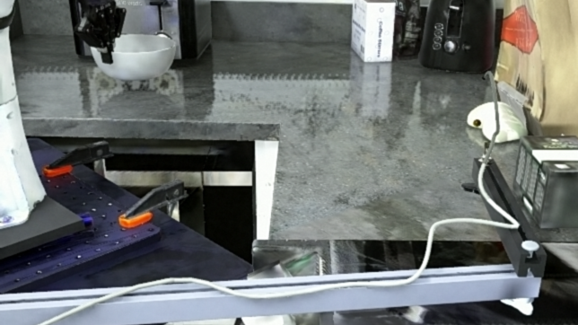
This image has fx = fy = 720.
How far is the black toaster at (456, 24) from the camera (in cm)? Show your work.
True size ≈ 17.0 cm
Opposite edges: (425, 22), (495, 28)
Apparent size = √((495 - 425)² + (28 - 22)²) = 70 px
Distance from the camera = focal length · true size / apparent size = 720 · 17.0 / 70 = 174.9 cm
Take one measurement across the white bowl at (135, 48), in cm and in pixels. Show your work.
True size ≈ 15.6 cm
Opposite edges: (93, 57), (173, 57)
Apparent size = 173 - 93 = 80 px
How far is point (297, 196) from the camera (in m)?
1.063
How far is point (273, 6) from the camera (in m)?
1.871
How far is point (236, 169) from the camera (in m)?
1.543
